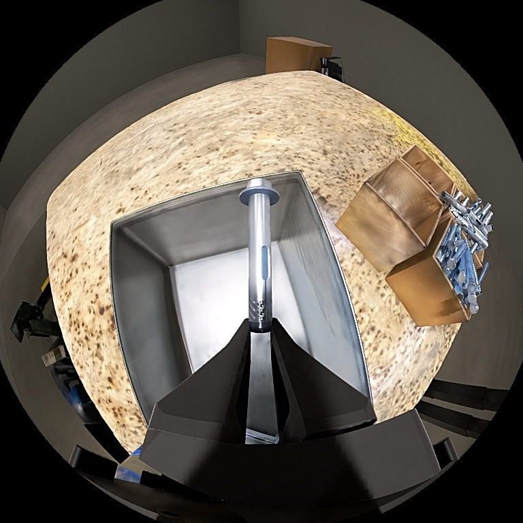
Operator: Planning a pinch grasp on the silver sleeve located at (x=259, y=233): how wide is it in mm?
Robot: Approximately 12 millimetres.
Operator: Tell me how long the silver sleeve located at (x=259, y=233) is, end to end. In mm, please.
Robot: Approximately 69 millimetres.
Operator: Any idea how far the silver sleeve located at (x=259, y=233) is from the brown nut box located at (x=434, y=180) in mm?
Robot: Approximately 404 millimetres.
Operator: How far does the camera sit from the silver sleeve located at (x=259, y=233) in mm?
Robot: Approximately 100 millimetres.
